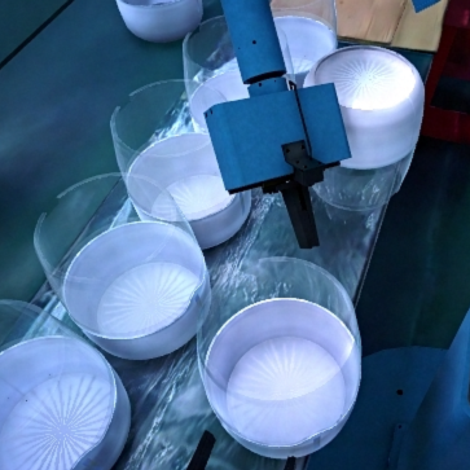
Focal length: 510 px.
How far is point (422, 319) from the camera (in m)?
1.473
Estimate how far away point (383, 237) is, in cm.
164.1
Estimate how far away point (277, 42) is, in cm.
52.5
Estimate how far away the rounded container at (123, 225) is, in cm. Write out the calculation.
Real size ≈ 21.5 cm
Edge pixels: (74, 184), (179, 347)
Size in pixels = √((179 − 74)² + (347 − 184)²) = 194 px
Depth = focal length × real size ÷ size in pixels = 510 × 21.5 ÷ 194 = 56.5 cm
